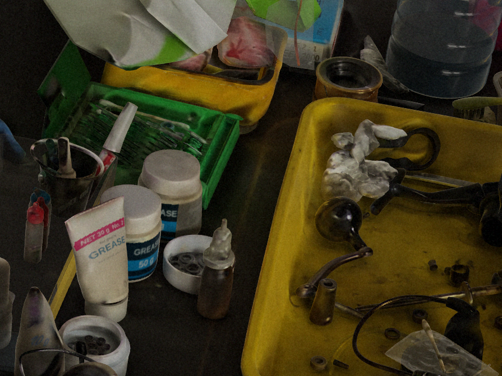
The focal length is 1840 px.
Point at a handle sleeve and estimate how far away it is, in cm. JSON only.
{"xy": [327, 297], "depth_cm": 123.4}
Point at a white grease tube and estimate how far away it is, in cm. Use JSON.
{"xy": [98, 271], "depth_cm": 119.8}
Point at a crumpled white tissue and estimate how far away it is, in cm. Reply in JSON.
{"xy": [344, 171], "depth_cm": 135.4}
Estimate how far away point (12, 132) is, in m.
1.405
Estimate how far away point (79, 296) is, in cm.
124.7
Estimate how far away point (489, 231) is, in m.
1.344
